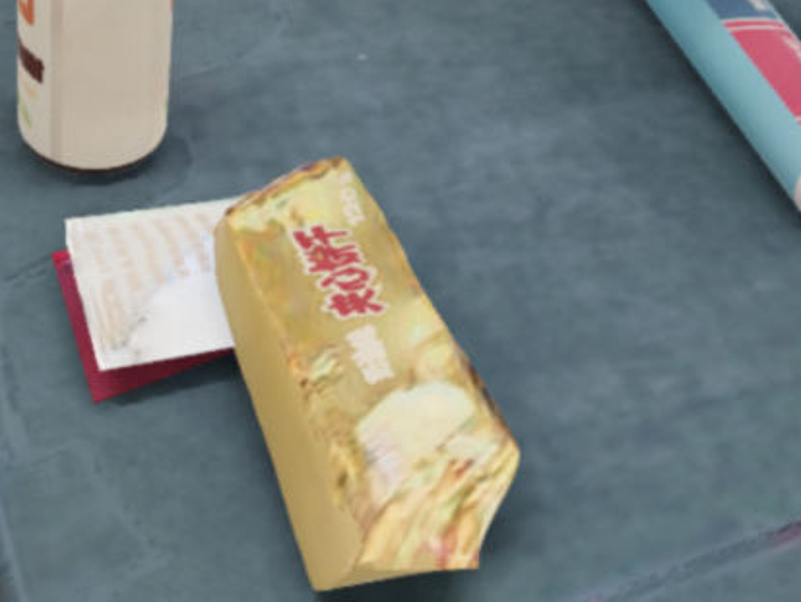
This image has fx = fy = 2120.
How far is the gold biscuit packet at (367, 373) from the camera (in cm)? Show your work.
Actual span ~ 8.6 cm
Endpoints: (256, 410), (457, 344)
Apparent span = sqrt((457 - 256)**2 + (410 - 344)**2) = 212 px
Depth = focal length * actual span / apparent span = 2120 * 8.6 / 212 = 86.0 cm
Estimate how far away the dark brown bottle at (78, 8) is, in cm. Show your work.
Actual span ~ 6.8 cm
Endpoints: (17, 8), (172, 8)
Apparent span = 172 - 17 = 155 px
Depth = focal length * actual span / apparent span = 2120 * 6.8 / 155 = 93.0 cm
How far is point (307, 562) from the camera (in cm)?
82.8
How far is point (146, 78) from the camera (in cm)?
95.5
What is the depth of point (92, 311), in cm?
88.9
